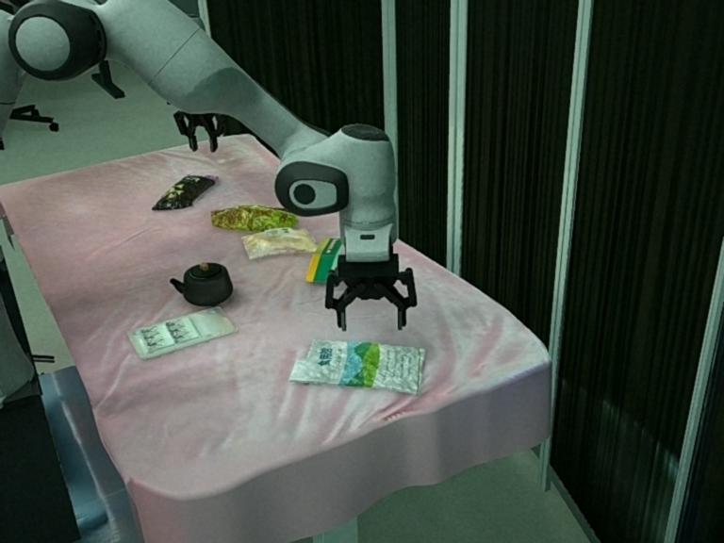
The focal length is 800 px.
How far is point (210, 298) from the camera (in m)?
1.53
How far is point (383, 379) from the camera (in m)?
1.30
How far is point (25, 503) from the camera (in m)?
1.40
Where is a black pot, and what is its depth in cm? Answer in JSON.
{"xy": [207, 288], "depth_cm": 152.8}
